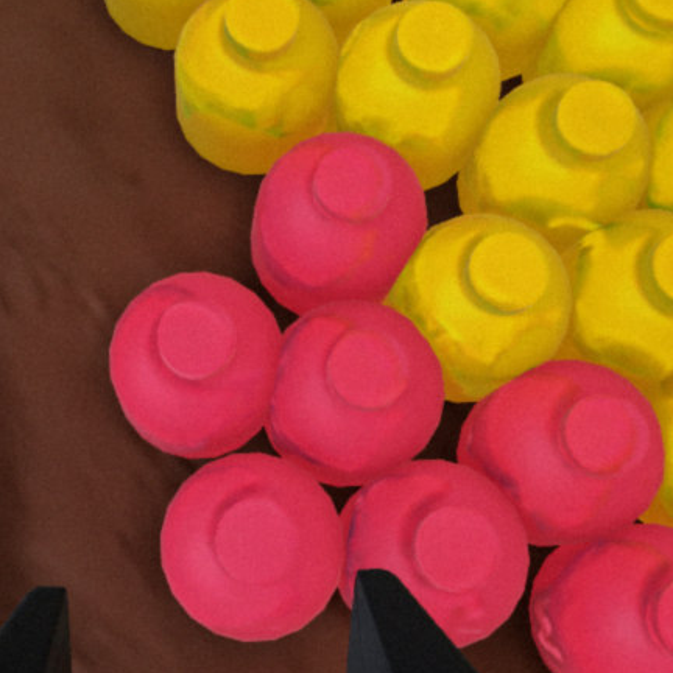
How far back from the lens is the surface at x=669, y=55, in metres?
0.207 m
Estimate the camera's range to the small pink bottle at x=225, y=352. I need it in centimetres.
18.1 cm
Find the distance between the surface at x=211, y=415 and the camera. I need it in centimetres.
19.0 cm
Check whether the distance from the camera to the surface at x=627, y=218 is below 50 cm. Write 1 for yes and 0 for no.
1
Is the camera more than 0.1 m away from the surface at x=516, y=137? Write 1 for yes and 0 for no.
1
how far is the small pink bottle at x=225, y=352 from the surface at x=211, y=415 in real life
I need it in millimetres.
13 mm
